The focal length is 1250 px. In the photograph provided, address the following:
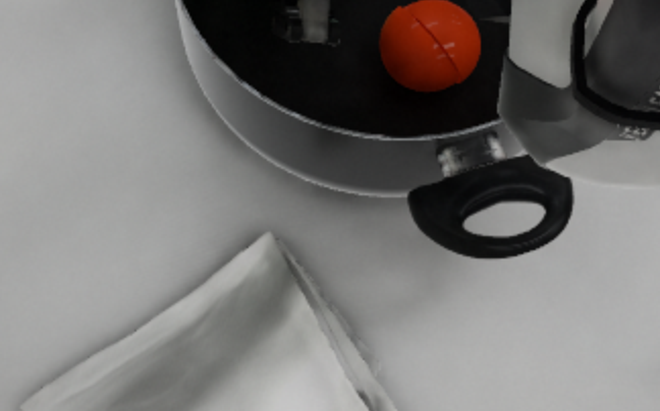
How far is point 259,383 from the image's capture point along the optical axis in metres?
0.671

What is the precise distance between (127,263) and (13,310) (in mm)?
66

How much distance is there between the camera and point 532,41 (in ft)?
1.470

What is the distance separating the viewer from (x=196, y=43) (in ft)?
2.160

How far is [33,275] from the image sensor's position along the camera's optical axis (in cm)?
70.6

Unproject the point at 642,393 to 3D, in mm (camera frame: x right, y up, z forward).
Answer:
(174, -105, 687)

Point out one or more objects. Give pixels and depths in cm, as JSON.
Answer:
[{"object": "toy tomato", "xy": [438, 37], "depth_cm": 71.2}]

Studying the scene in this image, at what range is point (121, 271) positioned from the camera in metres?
0.708

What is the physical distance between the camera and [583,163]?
45.0 centimetres

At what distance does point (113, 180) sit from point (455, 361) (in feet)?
0.728

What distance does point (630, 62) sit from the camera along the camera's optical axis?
325 mm

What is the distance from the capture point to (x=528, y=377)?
2.262 ft

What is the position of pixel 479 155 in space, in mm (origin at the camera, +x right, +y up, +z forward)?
(76, 25, 634)

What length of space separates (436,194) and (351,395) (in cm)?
11.9

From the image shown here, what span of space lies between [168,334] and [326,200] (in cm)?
12.1

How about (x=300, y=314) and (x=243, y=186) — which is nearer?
(x=300, y=314)
